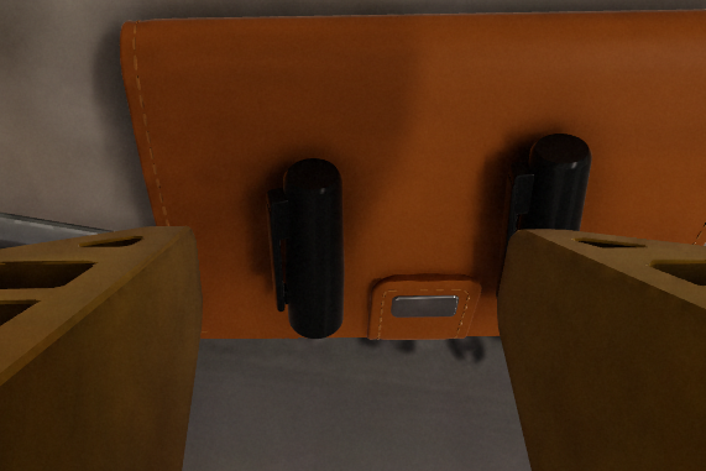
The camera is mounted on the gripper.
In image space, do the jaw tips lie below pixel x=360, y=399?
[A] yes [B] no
[B] no
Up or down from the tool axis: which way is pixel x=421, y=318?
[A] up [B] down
[B] down
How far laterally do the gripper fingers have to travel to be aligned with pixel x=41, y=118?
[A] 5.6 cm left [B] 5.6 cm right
[A] 5.6 cm left
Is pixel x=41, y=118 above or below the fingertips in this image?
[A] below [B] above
[B] above
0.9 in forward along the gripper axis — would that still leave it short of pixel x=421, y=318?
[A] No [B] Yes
[B] Yes
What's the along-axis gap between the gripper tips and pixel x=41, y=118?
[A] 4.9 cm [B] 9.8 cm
[A] 4.9 cm
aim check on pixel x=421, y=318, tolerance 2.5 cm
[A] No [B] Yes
[A] No
